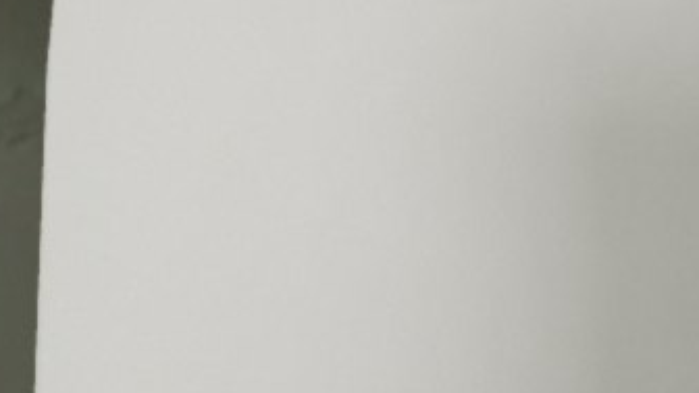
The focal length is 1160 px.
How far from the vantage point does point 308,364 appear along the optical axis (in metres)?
0.10

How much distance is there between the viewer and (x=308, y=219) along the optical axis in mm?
103

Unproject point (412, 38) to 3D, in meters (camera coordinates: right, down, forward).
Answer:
(0.006, -0.014, 0.103)

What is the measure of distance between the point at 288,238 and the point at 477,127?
0.76 inches

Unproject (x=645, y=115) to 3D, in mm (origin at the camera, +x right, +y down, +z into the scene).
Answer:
(26, -7, 99)

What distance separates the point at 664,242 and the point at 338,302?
0.03 meters

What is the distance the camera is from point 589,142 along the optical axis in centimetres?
10.0

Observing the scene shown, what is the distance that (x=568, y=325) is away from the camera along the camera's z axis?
99 millimetres

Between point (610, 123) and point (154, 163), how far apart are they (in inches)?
1.59

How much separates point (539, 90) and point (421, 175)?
1.3 centimetres

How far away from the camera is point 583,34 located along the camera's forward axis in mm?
101

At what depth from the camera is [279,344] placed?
10.2cm

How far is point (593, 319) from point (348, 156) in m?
0.03

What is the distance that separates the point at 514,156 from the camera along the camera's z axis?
10.1cm

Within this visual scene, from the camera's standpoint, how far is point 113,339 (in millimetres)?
104

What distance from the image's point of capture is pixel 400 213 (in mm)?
102

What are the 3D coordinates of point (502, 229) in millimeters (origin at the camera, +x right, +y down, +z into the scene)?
(13, 3, 100)

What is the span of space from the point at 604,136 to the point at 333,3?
0.088 feet
